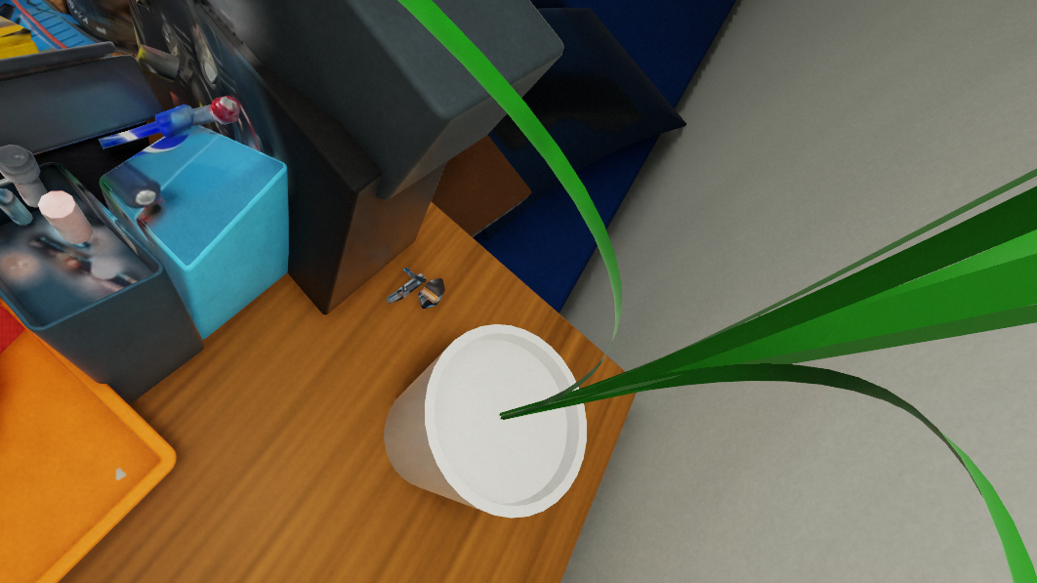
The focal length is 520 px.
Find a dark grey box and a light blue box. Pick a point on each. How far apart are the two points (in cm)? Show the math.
Dark grey box: at (93, 316), depth ≈ 21.0 cm
Light blue box: at (227, 196), depth ≈ 24.0 cm
Gap across the image ≈ 6.6 cm
Depth gap = 24.0 - 21.0 = 3.0 cm
Distance = √(gap across the image² + depth gap²) = √(6.6² + 3.0²) = 7.2 cm
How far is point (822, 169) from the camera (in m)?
0.500
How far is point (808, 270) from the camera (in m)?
0.410
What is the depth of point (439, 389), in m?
0.268
